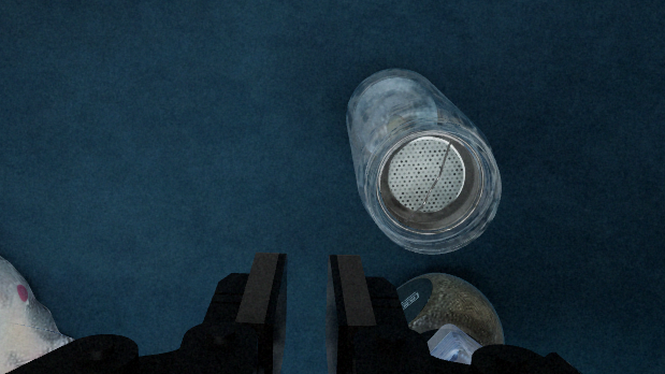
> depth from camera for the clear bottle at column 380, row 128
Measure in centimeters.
approx. 34.3 cm
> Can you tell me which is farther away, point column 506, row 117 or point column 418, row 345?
point column 506, row 117
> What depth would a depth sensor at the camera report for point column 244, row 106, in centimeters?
approx. 50.2 cm
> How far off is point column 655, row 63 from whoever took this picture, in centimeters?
approx. 49.9 cm
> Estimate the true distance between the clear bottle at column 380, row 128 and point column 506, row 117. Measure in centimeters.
approx. 19.3 cm
